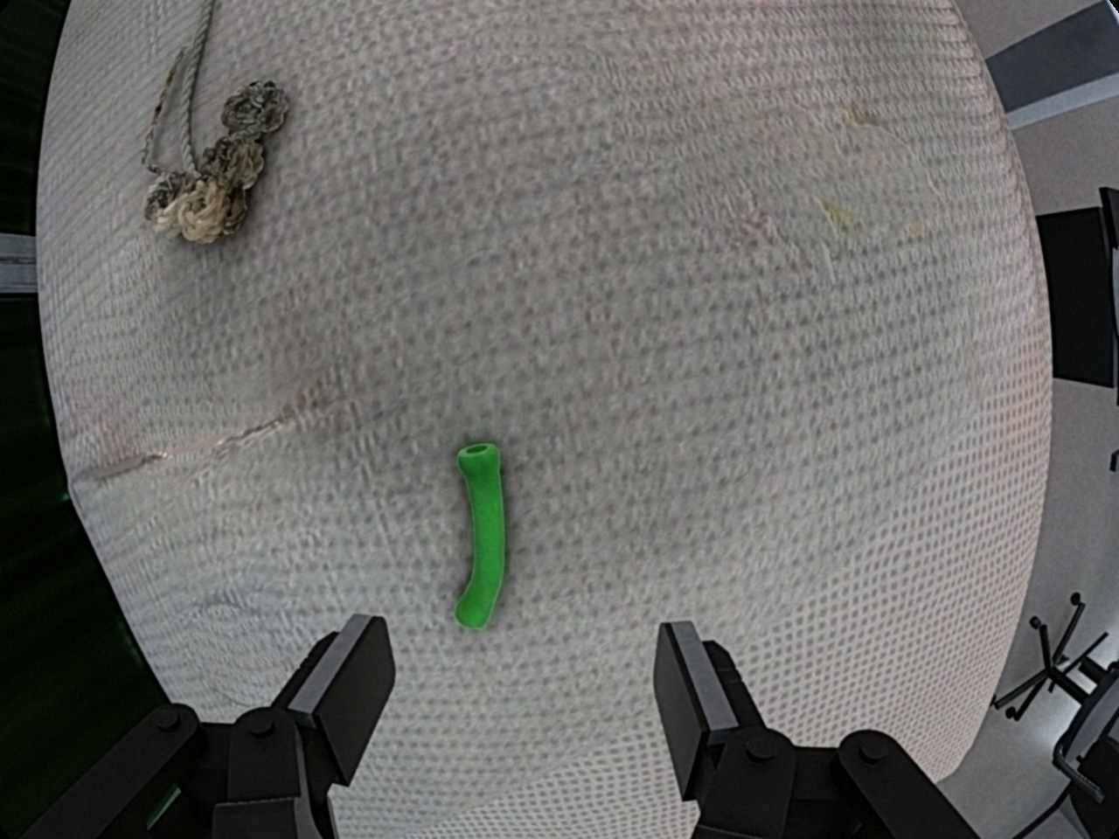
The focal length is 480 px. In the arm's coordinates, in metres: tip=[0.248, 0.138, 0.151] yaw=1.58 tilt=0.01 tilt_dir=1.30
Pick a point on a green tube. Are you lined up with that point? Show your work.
Green tube: pixel (489, 547)
Where the gripper would land: (535, 514)
Gap right in the image ≈ -0.017 m
Gap up in the image ≈ -0.010 m
Image right, in the arm's axes = (cos(yaw), sin(yaw)) = (cos(1.58), sin(1.58)) = (-0.009, 1.000)
Image up, in the arm's axes = (-sin(yaw), cos(yaw)) = (-1.000, -0.009)
Move = gap right · image right + gap up · image up = -0.017 · (-0.009, 1.000) + (-0.010) · (-1.000, -0.009) = (0.010, -0.017) m
Goal = tip + move = (0.248, 0.138) + (0.010, -0.017) = (0.258, 0.121) m
Length of the move = √(0.010² + (-0.017)²) = 0.01972 m
Lined up (within 0.02 m)? 0.01972 < 0.02, so yes
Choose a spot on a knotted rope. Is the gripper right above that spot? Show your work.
Knotted rope: pixel (174, 208)
Where the gripper would land: (535, 514)
Gap right in the image ≈ -0.154 m
Gap up in the image ≈ 0.135 m
Image right, in the arm's axes = (cos(yaw), sin(yaw)) = (cos(1.58), sin(1.58)) = (-0.009, 1.000)
Image up, in the arm's axes = (-sin(yaw), cos(yaw)) = (-1.000, -0.009)
Move = gap right · image right + gap up · image up = -0.154 · (-0.009, 1.000) + 0.135 · (-1.000, -0.009) = (-0.134, -0.155) m
Goal = tip + move = (0.248, 0.138) + (-0.134, -0.155) = (0.114, -0.017) m
Length of the move = √((-0.134)² + (-0.155)²) = 0.205 m
Lined up (within 0.02 m)? 0.205 ≥ 0.02, so no
